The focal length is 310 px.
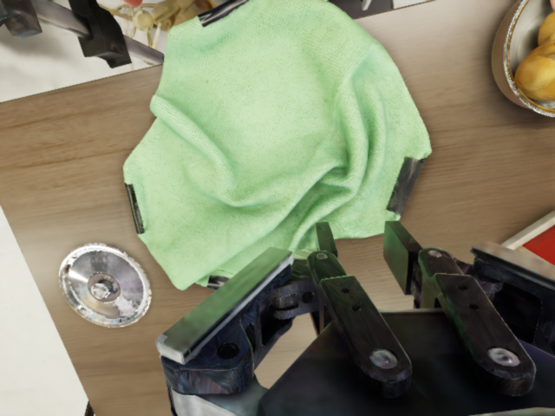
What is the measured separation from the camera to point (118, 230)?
1.007ft

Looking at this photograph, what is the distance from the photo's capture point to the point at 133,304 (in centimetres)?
32.9

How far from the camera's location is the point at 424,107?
0.251m

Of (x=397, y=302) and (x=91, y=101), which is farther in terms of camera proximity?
(x=397, y=302)

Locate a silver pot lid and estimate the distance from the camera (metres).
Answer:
(122, 284), 0.321 metres

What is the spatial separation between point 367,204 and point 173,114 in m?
0.173

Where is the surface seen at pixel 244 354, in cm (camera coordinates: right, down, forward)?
(-0.8, 3.6, 7.8)

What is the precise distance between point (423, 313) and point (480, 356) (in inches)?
0.97

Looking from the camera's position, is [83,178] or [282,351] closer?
[83,178]

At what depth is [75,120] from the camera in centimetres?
27.9

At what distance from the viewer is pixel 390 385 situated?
0.212 ft

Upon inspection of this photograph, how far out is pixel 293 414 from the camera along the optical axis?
0.065 meters

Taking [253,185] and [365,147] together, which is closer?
[365,147]

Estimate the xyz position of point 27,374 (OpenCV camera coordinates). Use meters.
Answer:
(-1.063, 0.709, 1.334)

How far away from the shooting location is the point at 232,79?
25.5 centimetres

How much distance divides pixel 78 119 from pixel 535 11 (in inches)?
14.60

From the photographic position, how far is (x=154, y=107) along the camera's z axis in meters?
0.238

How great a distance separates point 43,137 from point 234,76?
185 millimetres
